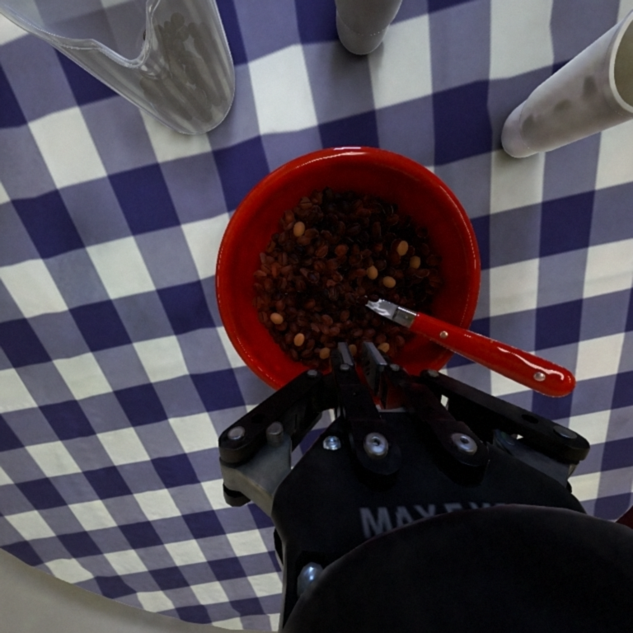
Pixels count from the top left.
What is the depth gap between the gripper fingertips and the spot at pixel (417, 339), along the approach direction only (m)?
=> Approximately 0.007 metres.
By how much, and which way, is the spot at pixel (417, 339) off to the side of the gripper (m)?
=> Maybe 0.051 metres to the right.
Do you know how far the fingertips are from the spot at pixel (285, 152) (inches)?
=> Distance is 6.2 inches.
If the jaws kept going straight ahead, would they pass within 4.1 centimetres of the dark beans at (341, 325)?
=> yes
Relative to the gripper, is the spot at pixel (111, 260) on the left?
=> yes
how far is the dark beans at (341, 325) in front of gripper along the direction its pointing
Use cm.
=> 1.1 centimetres or so.
